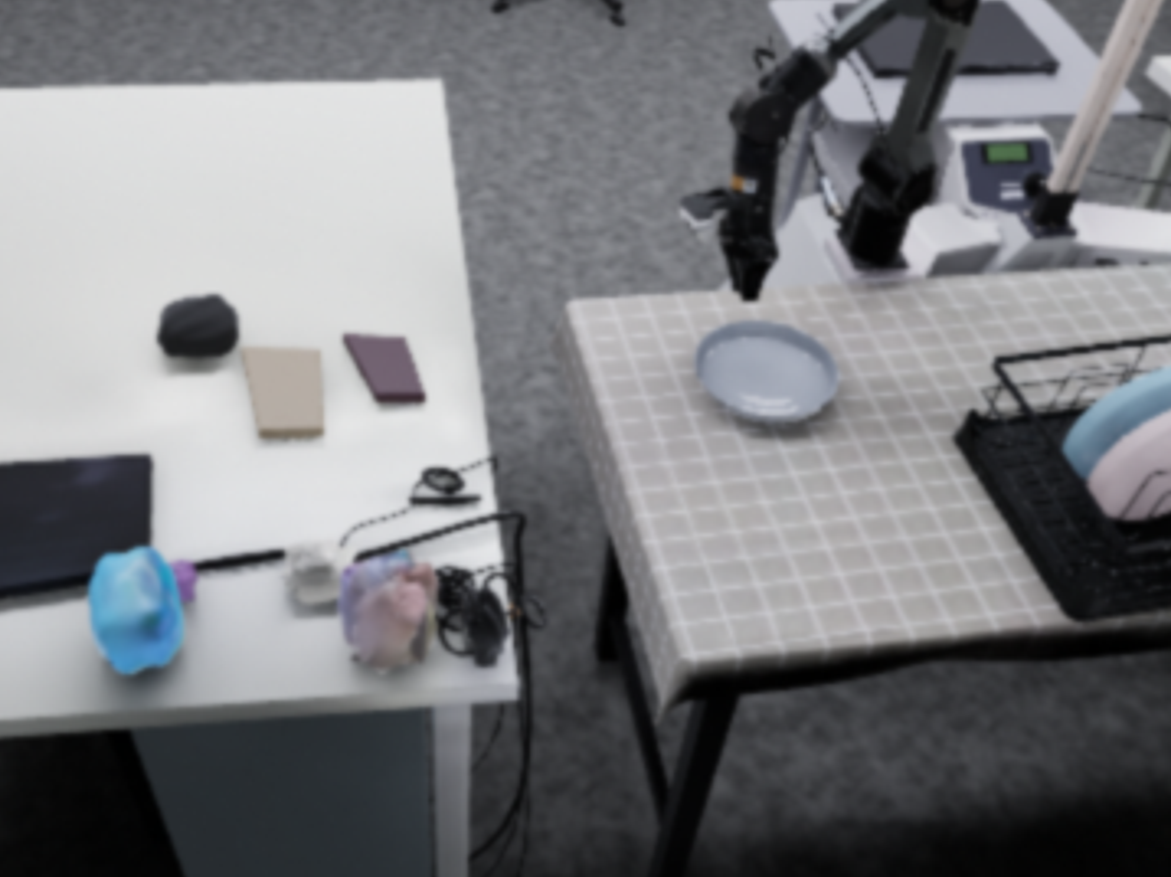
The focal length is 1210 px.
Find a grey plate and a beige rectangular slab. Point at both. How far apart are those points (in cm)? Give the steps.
Grey plate: at (724, 358), depth ~ 157.8 cm
Beige rectangular slab: at (286, 404), depth ~ 146.9 cm
Gap across the image ~ 55.2 cm
Depth gap = 157.8 - 146.9 = 10.9 cm
Total distance = sqrt(gap across the image**2 + depth gap**2) = sqrt(55.2**2 + 10.9**2) = 56.3 cm
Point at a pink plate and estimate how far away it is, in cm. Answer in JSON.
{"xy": [1169, 436], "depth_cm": 127.2}
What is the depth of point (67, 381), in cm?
150.4
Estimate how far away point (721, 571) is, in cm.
134.2
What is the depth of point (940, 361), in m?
1.597
